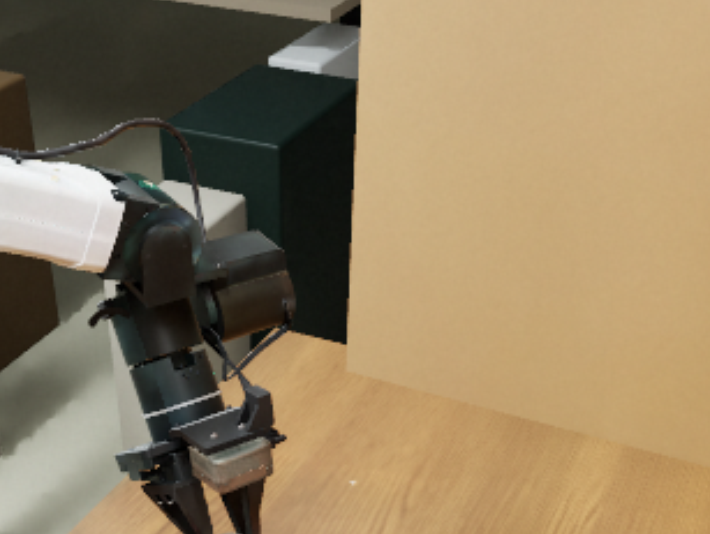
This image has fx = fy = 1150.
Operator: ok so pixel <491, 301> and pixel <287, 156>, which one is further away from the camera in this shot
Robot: pixel <287, 156>
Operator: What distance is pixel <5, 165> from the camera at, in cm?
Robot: 69.9 cm
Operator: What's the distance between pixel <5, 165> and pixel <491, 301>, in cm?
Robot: 59.4 cm
